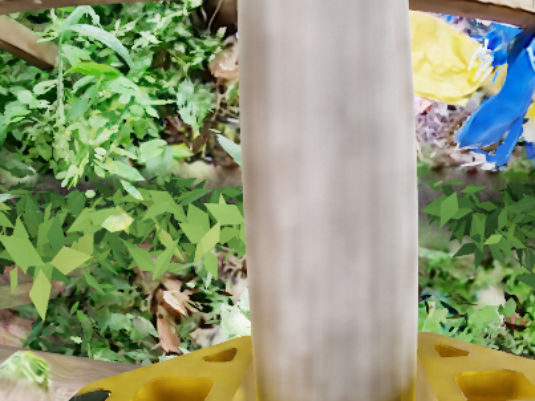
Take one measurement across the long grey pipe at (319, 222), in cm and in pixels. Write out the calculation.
True size: about 2.5 cm
Opposite edges: (244, 225), (418, 219)
Apparent size = sqrt((418 - 244)^2 + (225 - 219)^2) = 174 px
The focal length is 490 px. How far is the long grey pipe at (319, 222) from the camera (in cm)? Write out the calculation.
Distance = focal length * true size / apparent size = 490 * 2.5 / 174 = 7.0 cm
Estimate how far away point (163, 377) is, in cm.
7.5
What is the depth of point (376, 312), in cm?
6.7
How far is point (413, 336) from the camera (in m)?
0.07
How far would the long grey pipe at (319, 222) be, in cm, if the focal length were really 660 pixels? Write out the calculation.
Distance = focal length * true size / apparent size = 660 * 2.5 / 174 = 9.5 cm
